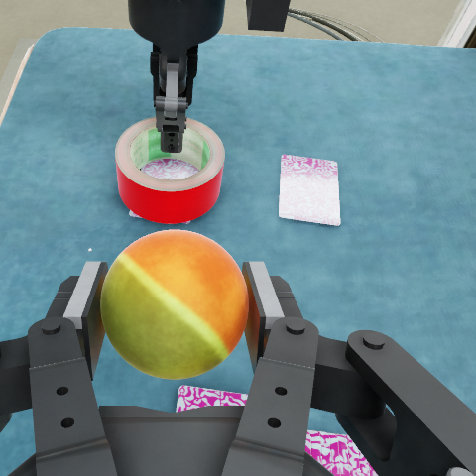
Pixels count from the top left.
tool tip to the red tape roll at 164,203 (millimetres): 261
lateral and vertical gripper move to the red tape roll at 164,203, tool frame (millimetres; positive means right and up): -12, -59
